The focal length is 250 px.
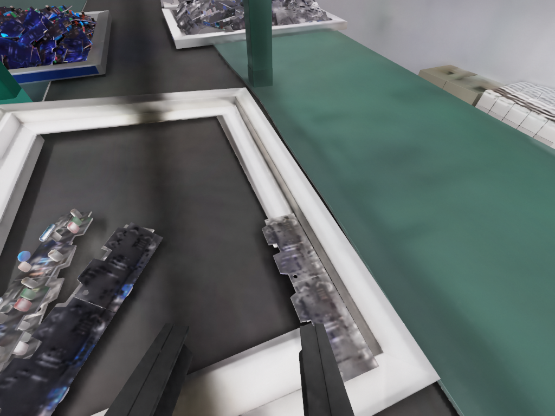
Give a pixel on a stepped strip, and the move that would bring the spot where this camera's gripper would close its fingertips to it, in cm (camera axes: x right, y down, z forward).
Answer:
(298, 254), offset (3.7, -2.5, 10.0)

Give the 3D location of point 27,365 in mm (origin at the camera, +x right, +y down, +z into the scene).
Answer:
(-169, 107, 171)

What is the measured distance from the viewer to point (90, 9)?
35.88 inches

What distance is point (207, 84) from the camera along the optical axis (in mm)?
517

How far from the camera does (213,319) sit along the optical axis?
8.56 inches

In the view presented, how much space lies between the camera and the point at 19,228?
278mm

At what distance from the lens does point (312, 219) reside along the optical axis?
26.3 cm

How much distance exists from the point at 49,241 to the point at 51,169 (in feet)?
0.50

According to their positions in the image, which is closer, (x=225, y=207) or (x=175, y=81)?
(x=225, y=207)

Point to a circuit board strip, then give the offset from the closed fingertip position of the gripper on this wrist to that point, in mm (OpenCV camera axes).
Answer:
[60, 239], offset (-195, -38, 110)

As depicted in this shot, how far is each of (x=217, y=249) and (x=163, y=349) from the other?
149 mm

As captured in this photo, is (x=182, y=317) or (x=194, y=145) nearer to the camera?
(x=182, y=317)

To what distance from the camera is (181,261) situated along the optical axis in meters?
0.25

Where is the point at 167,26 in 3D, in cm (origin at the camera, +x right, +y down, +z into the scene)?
(-34.2, -56.4, 78.3)

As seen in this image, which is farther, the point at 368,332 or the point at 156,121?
the point at 156,121

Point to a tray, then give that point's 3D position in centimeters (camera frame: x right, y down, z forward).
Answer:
(178, 39), at (-24.5, -41.7, 62.6)

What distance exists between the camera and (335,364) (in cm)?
10.8

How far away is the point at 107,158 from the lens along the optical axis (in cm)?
35.8

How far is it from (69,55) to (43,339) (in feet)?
2.04

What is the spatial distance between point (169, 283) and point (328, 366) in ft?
0.59
